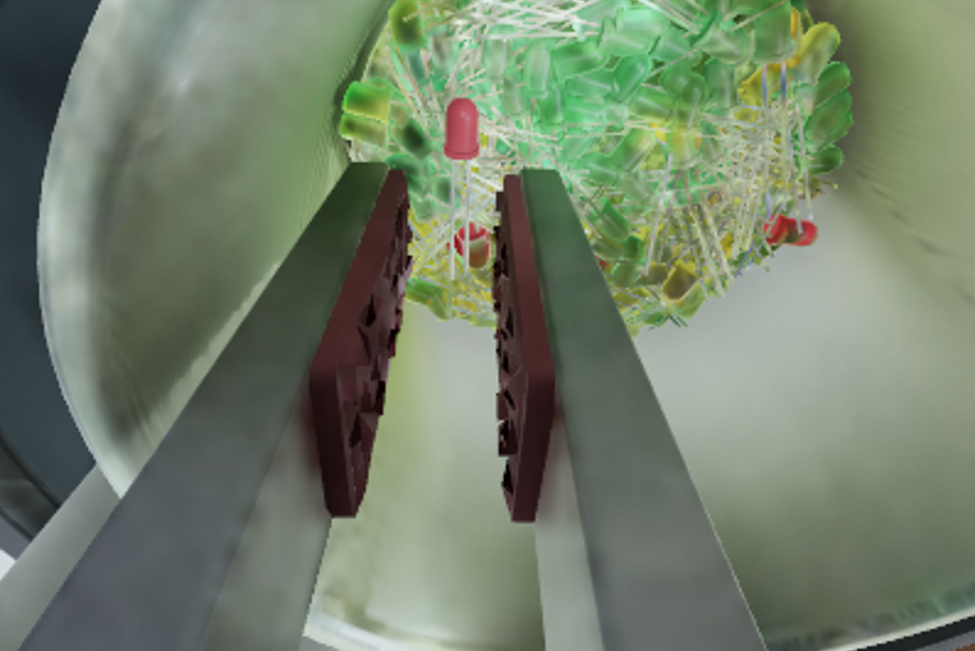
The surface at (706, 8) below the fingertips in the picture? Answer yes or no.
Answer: No.
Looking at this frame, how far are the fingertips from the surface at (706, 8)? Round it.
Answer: 2 inches.
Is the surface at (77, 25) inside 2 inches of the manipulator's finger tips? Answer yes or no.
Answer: No.
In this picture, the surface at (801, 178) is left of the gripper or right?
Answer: Right.
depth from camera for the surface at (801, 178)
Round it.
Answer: 4 inches.
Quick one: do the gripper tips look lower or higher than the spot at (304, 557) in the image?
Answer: Higher.
